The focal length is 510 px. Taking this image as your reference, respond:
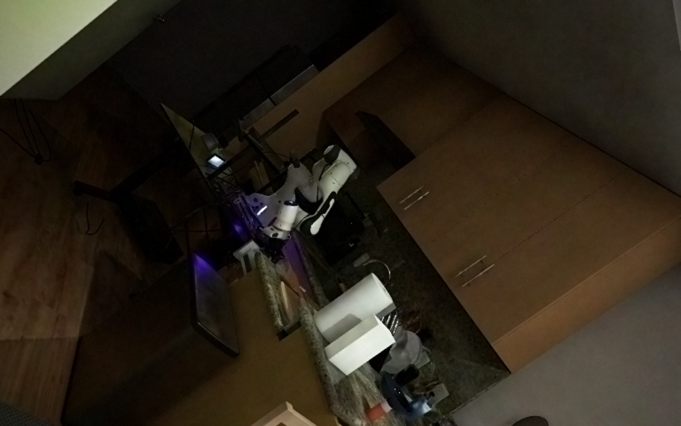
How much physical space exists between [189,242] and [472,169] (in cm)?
218.6

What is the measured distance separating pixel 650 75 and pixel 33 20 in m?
2.10

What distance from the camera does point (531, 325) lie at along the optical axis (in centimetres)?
238.9

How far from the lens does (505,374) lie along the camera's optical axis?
2.56 m

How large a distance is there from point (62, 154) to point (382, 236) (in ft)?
7.17

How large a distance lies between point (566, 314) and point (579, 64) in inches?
47.13

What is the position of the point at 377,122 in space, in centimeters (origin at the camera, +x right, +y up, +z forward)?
(29.1, 71.2, 399.6)

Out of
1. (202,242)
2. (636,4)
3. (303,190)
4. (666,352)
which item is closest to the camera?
(636,4)

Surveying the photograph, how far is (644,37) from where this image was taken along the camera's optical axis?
1.87 m

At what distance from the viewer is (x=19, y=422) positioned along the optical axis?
1724 mm

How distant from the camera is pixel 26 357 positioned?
1918mm

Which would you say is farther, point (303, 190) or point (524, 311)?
point (303, 190)

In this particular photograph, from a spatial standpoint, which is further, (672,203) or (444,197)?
(444,197)

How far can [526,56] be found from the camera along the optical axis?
113.20 inches

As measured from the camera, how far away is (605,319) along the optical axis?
8.165 ft

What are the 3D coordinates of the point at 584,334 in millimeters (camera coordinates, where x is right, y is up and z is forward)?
(1208, -598, 2498)

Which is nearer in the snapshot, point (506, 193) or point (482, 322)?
point (482, 322)

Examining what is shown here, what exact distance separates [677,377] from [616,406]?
0.28 meters

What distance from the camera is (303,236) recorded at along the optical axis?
135.67 inches

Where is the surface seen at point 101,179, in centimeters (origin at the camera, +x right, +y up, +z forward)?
(-159.8, 22.2, 337.8)

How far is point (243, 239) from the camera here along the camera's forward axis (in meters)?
2.63

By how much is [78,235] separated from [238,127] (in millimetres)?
1117

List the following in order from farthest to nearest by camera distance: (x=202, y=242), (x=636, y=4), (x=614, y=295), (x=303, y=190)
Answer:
(x=202, y=242) → (x=303, y=190) → (x=614, y=295) → (x=636, y=4)
